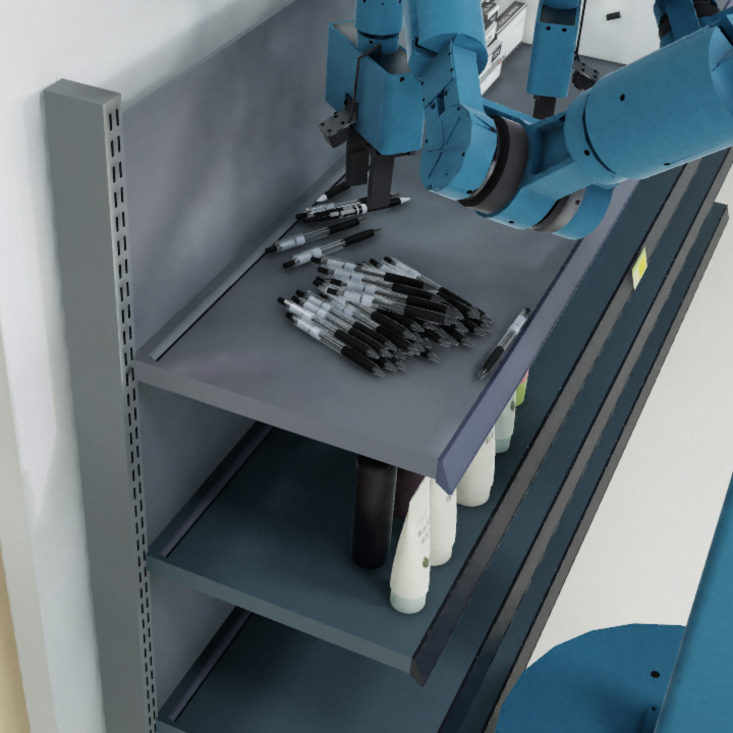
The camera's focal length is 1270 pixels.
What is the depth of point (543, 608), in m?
2.191
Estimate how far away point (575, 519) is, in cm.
236.4
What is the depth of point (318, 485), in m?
1.530
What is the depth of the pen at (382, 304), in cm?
131.7
